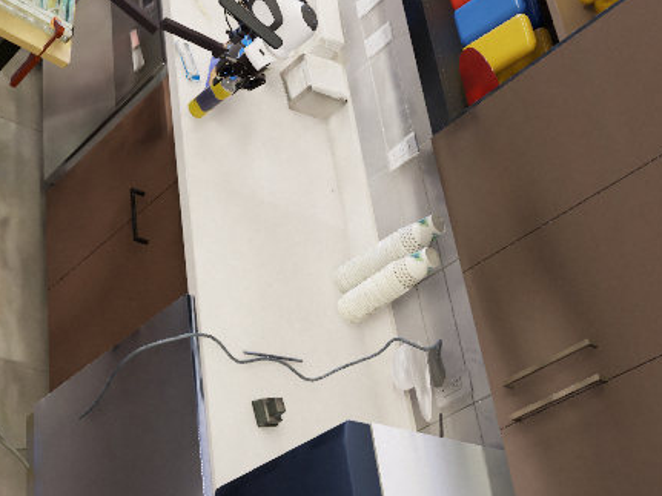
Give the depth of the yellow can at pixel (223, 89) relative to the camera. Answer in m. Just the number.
2.9
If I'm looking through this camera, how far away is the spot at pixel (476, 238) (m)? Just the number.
2.4
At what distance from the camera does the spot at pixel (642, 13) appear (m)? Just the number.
2.2
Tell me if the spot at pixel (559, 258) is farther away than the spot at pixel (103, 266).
no
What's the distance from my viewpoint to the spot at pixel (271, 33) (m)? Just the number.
2.4
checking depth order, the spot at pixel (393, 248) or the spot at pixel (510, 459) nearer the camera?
spot at pixel (510, 459)
